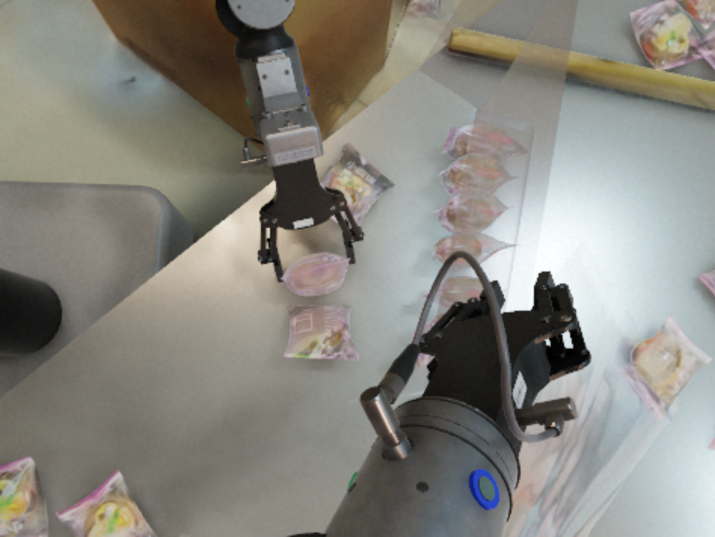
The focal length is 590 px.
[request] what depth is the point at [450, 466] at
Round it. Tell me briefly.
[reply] Roughly 21 cm.
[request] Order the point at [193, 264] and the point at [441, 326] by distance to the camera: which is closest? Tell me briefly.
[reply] The point at [441, 326], I think.
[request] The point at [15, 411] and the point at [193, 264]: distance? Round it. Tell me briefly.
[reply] Roughly 24 cm.
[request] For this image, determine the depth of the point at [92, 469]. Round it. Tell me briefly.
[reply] Looks like 63 cm.
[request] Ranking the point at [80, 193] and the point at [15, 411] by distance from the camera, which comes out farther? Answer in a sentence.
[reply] The point at [80, 193] is the more distant one.
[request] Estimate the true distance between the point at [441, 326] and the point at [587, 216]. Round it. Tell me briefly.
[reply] Straight line: 44 cm.
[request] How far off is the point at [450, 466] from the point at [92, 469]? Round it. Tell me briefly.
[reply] approx 55 cm
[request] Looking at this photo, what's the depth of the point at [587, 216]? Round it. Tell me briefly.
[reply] Somewhere near 71 cm.
